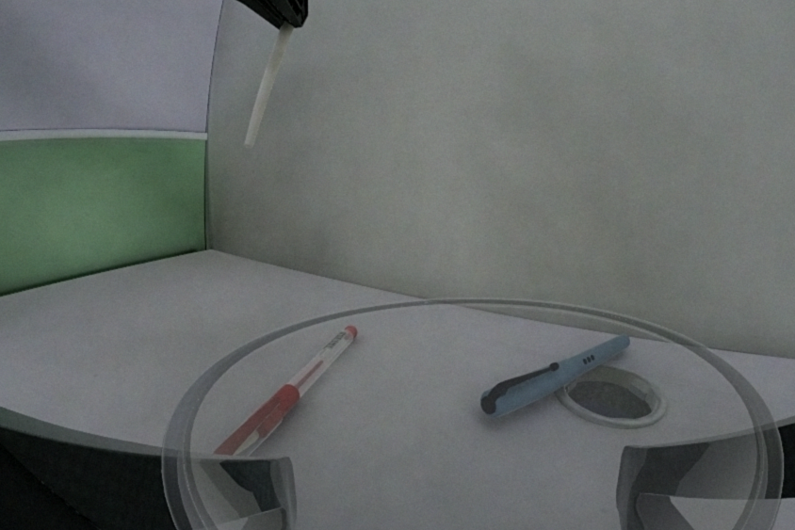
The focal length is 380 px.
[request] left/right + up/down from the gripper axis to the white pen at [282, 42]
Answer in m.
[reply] Left by 0.08 m, up by 0.17 m.
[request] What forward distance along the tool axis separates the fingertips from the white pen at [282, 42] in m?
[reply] 0.09 m.
